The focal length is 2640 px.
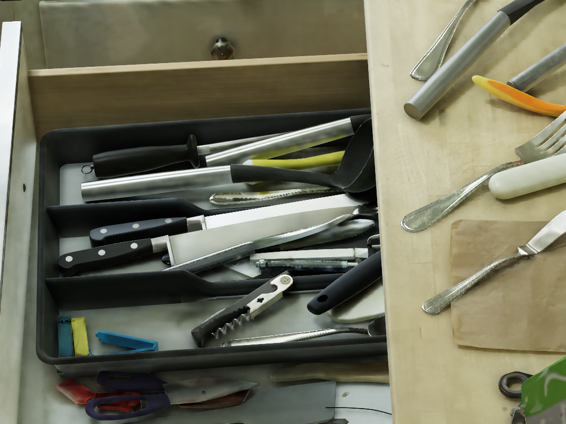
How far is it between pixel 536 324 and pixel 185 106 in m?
0.609

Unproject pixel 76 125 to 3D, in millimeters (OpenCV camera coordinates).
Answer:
(-221, -92, 2823)

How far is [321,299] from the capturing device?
260.8 cm

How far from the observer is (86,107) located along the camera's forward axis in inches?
110.47

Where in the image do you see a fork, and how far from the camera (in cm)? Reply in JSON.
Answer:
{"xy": [413, 221], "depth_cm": 244.4}

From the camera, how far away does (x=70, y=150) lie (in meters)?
2.793

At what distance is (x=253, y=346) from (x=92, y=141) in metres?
0.368

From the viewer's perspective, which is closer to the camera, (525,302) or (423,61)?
(525,302)

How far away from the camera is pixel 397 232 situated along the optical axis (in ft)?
7.994

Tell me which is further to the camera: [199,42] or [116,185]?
[199,42]

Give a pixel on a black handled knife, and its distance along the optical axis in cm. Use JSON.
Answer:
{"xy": [186, 226], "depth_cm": 270.0}

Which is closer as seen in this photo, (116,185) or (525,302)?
(525,302)

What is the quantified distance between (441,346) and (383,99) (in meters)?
0.340

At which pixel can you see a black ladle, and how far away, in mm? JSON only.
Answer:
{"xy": [358, 149], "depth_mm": 2761}

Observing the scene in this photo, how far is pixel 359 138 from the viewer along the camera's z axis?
2.758 metres

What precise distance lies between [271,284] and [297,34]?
33.64 inches

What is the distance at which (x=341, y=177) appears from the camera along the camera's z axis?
2.748 metres

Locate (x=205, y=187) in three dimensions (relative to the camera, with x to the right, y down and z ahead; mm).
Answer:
(-81, -26, 2765)

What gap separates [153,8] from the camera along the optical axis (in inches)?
133.51

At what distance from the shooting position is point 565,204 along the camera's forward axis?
245.9 cm
